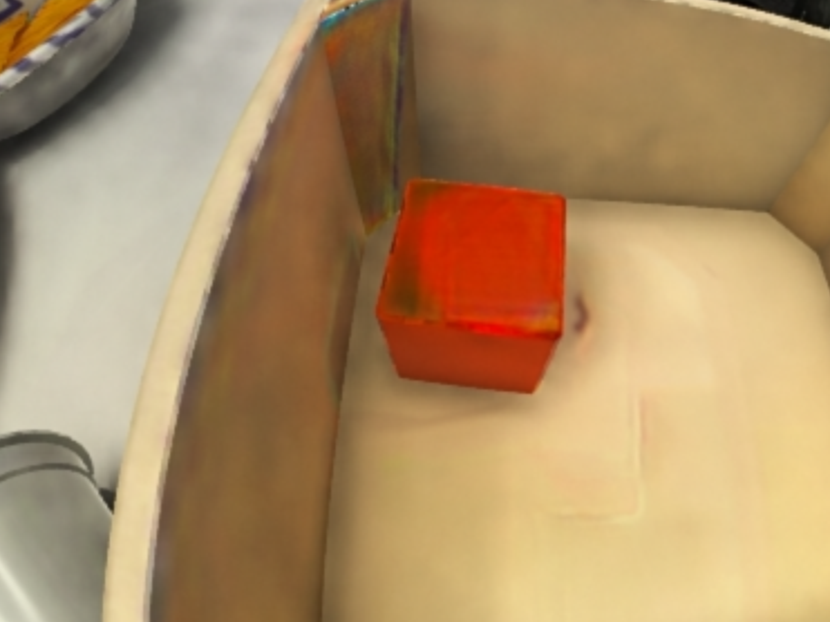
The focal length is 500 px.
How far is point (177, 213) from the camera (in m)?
0.121
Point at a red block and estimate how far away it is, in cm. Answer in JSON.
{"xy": [441, 321], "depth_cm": 7.2}
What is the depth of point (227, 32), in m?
0.173
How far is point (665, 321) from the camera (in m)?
0.106
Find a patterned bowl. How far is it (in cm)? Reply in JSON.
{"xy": [79, 50], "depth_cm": 13.5}
